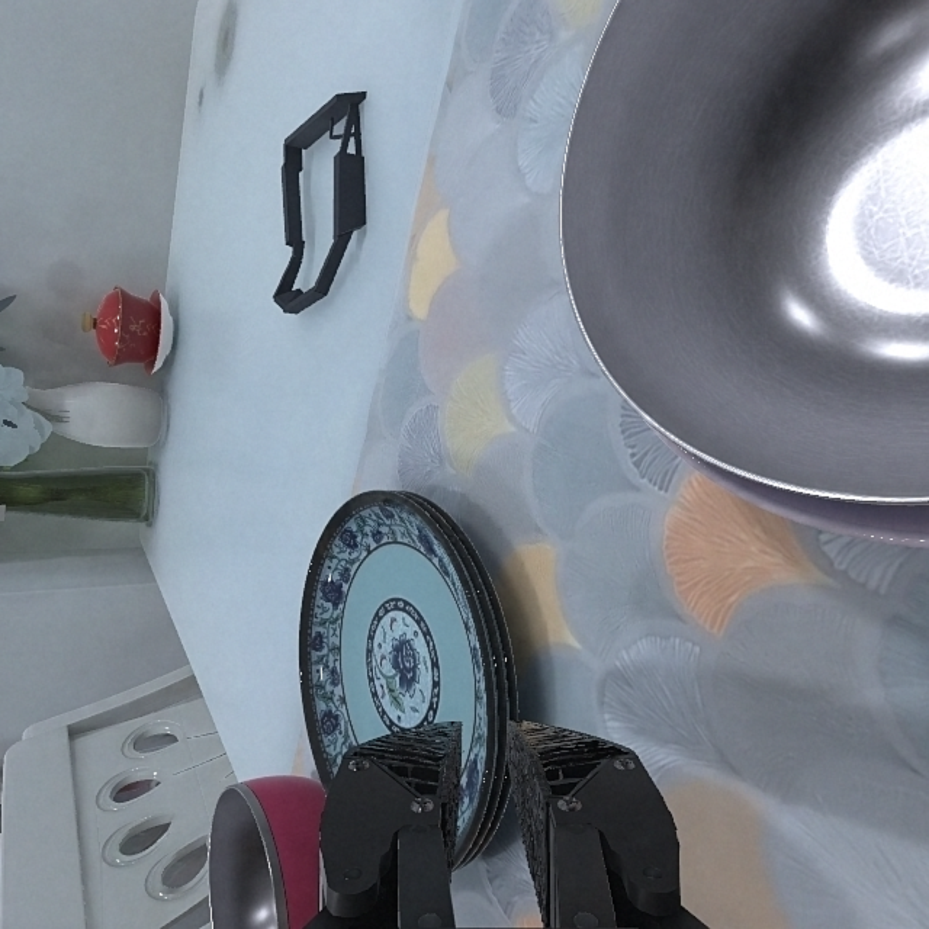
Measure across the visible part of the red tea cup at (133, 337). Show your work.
Physical size ≈ 8.7 cm
Edges: (132, 362), (137, 296)
Size in pixels = sqrt((137 - 132)^2 + (362 - 296)^2) = 66 px
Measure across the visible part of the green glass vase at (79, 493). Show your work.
Physical size ≈ 6.8 cm
Edges: (79, 469), (79, 519)
Size in pixels = 519 - 469 = 50 px
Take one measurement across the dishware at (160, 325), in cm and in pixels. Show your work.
Physical size ≈ 9.7 cm
Edges: (156, 370), (163, 297)
Size in pixels = sqrt((163 - 156)^2 + (370 - 297)^2) = 73 px
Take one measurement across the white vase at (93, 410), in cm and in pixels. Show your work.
Physical size ≈ 8.6 cm
Edges: (93, 382), (93, 445)
Size in pixels = 445 - 382 = 63 px
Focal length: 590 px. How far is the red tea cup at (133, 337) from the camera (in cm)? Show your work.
Distance = focal length * physical size / size in pixels = 590 * 8.7 / 66 = 77.8 cm
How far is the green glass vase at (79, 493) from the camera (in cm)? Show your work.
Distance = focal length * physical size / size in pixels = 590 * 6.8 / 50 = 80.2 cm
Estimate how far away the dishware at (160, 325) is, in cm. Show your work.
Distance = focal length * physical size / size in pixels = 590 * 9.7 / 73 = 78.4 cm
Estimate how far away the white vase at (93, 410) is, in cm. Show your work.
Distance = focal length * physical size / size in pixels = 590 * 8.6 / 63 = 80.5 cm
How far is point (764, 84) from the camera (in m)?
0.138
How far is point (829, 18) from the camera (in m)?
0.129
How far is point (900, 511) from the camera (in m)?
0.101
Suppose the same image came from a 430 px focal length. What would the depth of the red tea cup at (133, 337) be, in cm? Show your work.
Distance = focal length * physical size / size in pixels = 430 * 8.7 / 66 = 56.7 cm
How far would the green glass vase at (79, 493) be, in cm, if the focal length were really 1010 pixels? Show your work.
Distance = focal length * physical size / size in pixels = 1010 * 6.8 / 50 = 137.4 cm
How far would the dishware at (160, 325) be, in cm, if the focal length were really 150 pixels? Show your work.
Distance = focal length * physical size / size in pixels = 150 * 9.7 / 73 = 19.9 cm
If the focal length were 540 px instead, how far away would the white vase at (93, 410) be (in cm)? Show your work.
Distance = focal length * physical size / size in pixels = 540 * 8.6 / 63 = 73.7 cm
